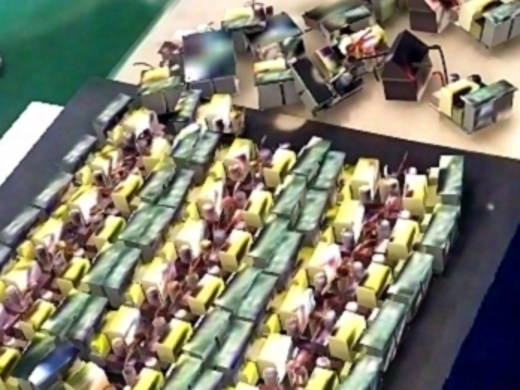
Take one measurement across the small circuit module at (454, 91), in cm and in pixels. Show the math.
Real size ≈ 10.9 cm
Edges: (385, 59), (508, 117)
Apparent size = √((508 - 385)² + (117 - 59)²) = 136 px
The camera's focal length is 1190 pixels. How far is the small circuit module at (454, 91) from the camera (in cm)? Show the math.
Depth = focal length · real size / apparent size = 1190 · 10.9 / 136 = 95.4 cm
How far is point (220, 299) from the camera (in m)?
0.865
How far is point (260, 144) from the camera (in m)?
1.021
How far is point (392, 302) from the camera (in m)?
0.821
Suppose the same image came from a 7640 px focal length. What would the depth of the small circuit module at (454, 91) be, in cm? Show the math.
Depth = focal length · real size / apparent size = 7640 · 10.9 / 136 = 612.3 cm
